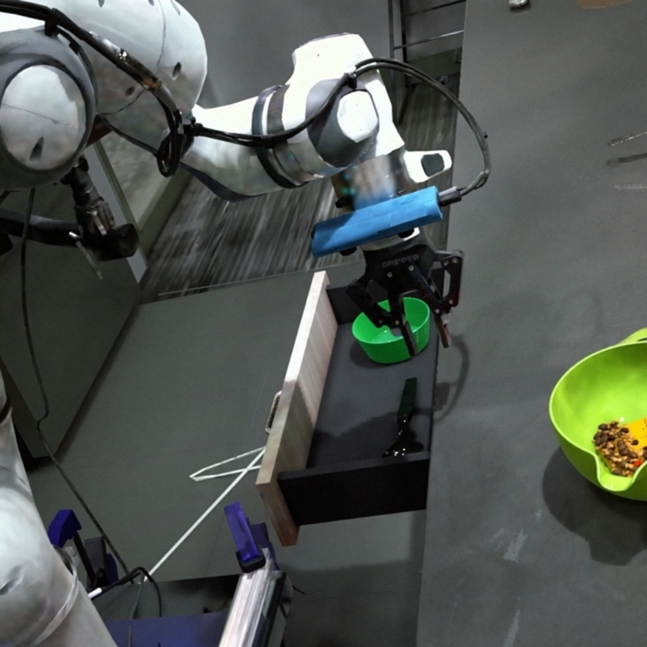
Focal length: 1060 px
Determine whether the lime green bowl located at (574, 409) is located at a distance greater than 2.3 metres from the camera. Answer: No.
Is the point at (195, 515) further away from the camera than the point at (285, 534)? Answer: Yes.
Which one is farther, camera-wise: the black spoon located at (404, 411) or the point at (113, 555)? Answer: point at (113, 555)
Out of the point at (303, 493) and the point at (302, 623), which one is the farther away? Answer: point at (302, 623)
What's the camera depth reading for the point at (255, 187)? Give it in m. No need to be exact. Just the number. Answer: 1.1
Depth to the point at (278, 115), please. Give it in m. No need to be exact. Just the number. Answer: 1.0
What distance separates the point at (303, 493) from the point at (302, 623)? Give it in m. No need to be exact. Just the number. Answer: 1.1
